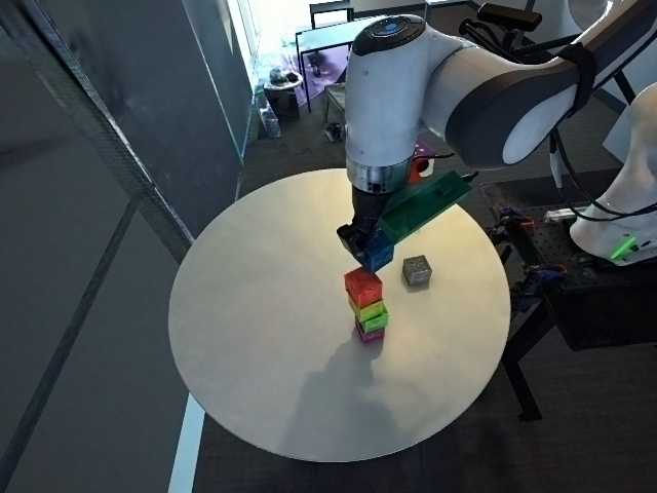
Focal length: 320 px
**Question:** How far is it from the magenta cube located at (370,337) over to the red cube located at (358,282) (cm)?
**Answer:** 19cm.

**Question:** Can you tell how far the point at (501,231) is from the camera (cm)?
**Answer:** 99cm.

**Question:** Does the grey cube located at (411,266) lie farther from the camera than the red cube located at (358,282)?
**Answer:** Yep.

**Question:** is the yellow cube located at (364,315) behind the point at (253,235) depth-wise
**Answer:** Nope.

